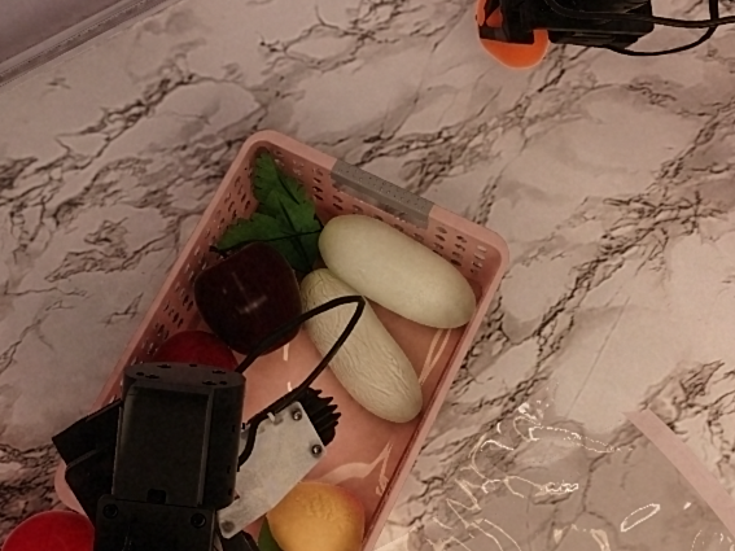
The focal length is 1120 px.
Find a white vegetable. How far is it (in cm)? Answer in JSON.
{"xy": [396, 266], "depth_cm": 82.0}
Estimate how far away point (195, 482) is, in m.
0.486
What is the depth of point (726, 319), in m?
0.881
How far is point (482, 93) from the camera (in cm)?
92.5
